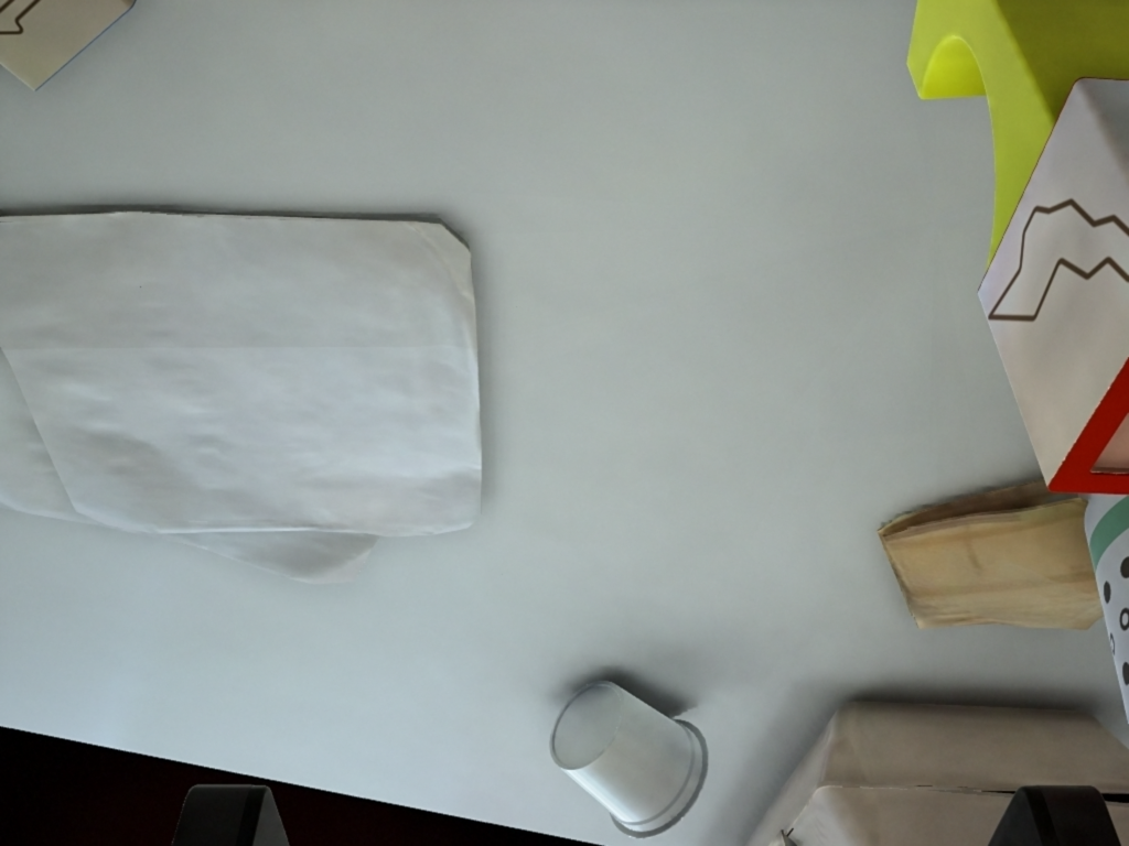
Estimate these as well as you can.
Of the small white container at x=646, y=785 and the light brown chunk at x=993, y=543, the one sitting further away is the small white container.
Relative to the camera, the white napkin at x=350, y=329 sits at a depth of 12 inches.
